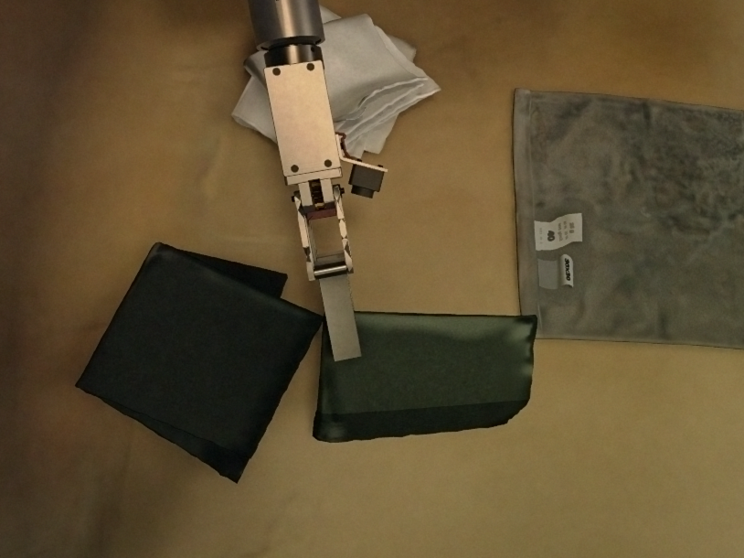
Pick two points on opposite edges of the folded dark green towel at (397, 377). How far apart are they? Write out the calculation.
Actual size ≈ 16.9 cm
Edge pixels: (319, 376), (532, 381)
Apparent size = √((532 − 319)² + (381 − 376)²) = 213 px
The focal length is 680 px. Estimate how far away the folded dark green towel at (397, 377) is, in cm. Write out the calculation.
Distance = focal length × actual size ÷ apparent size = 680 × 16.9 ÷ 213 = 54.0 cm
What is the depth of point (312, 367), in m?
0.679
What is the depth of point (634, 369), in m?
0.720
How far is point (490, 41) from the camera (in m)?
0.823
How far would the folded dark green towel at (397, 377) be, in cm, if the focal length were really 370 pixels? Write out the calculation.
Distance = focal length × actual size ÷ apparent size = 370 × 16.9 ÷ 213 = 29.4 cm
